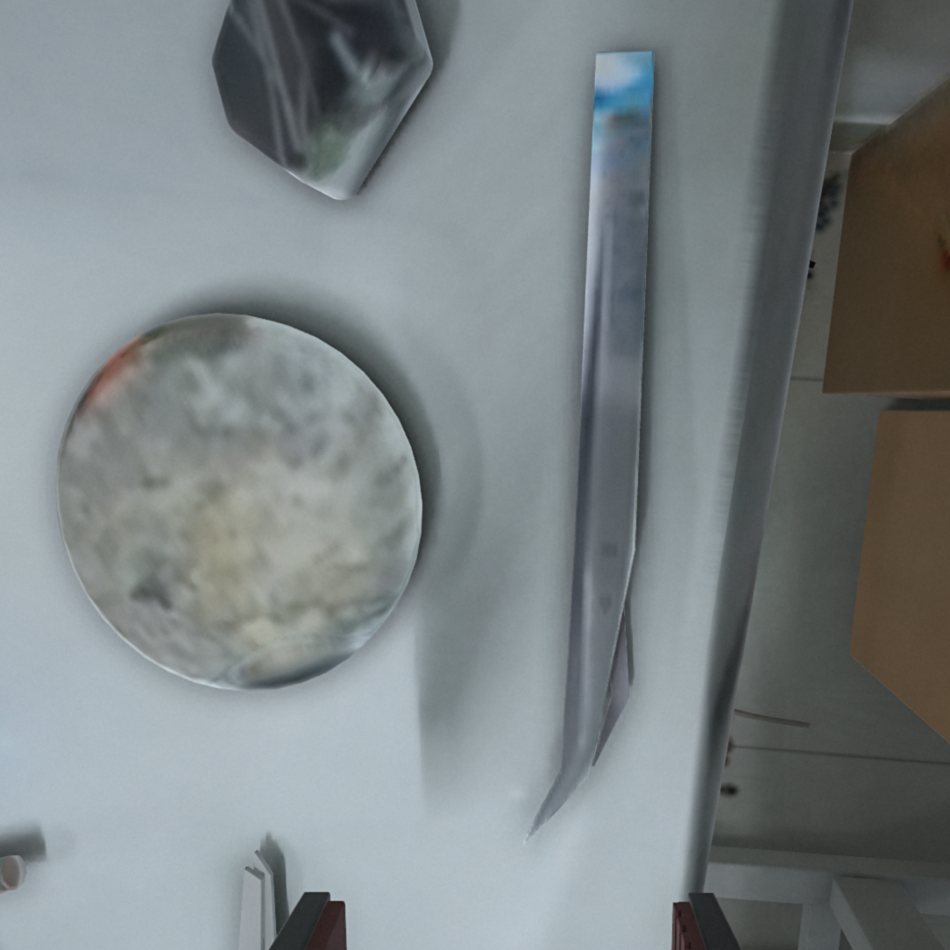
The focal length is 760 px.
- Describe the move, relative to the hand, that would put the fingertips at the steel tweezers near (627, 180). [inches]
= right 0.9, up 5.6, forward 1.1
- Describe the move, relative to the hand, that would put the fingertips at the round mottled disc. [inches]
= left 1.8, up 3.6, forward 0.9
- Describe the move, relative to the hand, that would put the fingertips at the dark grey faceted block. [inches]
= left 1.4, up 5.9, forward 0.6
